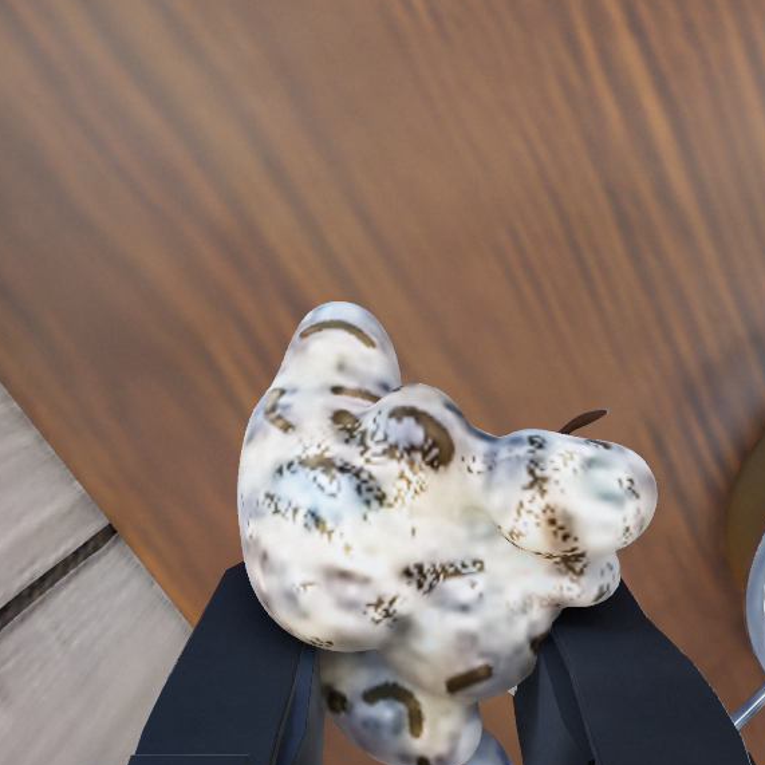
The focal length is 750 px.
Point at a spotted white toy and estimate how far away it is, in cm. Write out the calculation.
Position in the image: (339, 485)
Edge pixels: (239, 458), (557, 617)
Span in pixels = √((557 - 239)² + (617 - 458)²) = 356 px
True span ≈ 4.2 cm
Distance = focal length · true span / span in pixels = 750 · 4.2 / 356 = 8.8 cm
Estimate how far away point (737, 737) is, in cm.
7.3
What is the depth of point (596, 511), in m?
0.081
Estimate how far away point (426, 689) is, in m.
0.092
